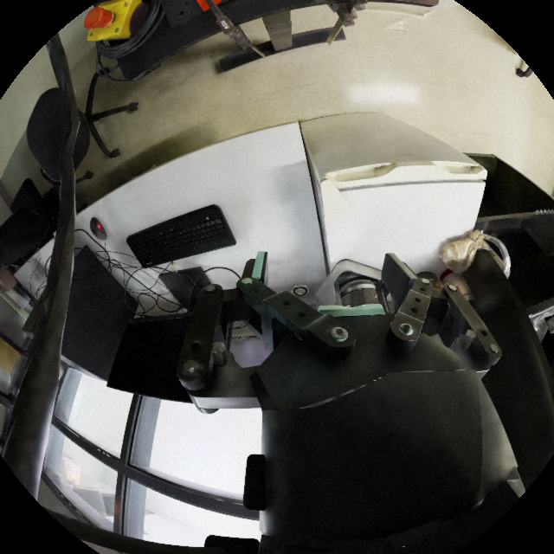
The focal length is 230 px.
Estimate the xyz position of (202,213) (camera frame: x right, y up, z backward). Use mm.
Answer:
(-238, 202, -674)

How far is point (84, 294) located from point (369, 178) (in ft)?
3.80

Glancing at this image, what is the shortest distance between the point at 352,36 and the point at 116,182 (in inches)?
68.71

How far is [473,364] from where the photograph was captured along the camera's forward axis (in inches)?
2.71

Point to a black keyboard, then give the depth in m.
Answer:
(164,241), 0.749 m

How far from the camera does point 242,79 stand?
84.2cm

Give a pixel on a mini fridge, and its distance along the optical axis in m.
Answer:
[351, 137], 0.621 m

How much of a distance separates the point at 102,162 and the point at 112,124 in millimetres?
309

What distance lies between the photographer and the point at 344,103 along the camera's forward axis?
91.6 centimetres

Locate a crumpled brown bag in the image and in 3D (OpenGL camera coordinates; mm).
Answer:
(454, 258), at (529, 56, -532)

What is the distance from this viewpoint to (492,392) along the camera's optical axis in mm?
416

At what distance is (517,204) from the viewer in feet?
2.69

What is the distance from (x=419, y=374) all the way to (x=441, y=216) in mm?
647

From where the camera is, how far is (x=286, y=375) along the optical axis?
6.9 centimetres

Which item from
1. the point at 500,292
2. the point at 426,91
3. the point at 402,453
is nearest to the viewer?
the point at 402,453

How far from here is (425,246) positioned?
1.885 ft

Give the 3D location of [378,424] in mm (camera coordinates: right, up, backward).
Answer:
(19, -27, -33)

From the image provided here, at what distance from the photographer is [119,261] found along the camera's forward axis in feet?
2.86

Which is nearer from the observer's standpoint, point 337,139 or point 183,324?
point 337,139

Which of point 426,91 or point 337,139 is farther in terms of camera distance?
point 426,91
